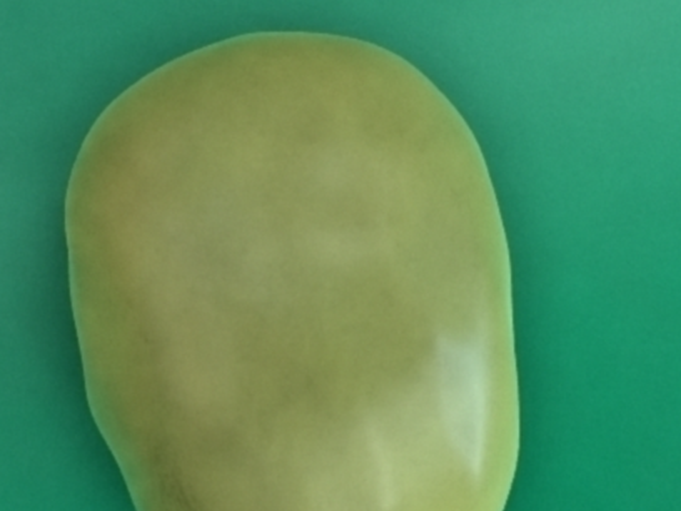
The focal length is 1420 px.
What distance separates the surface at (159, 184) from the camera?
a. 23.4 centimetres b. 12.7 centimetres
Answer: b
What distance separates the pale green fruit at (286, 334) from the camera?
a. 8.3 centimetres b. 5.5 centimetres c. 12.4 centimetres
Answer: c
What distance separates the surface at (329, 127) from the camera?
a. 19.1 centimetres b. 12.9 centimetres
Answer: b
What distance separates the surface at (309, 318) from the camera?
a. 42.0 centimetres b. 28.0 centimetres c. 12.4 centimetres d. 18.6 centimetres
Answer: c
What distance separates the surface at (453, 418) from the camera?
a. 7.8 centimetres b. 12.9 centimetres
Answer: b
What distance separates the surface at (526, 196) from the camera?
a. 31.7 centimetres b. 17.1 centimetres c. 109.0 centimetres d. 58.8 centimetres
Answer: b
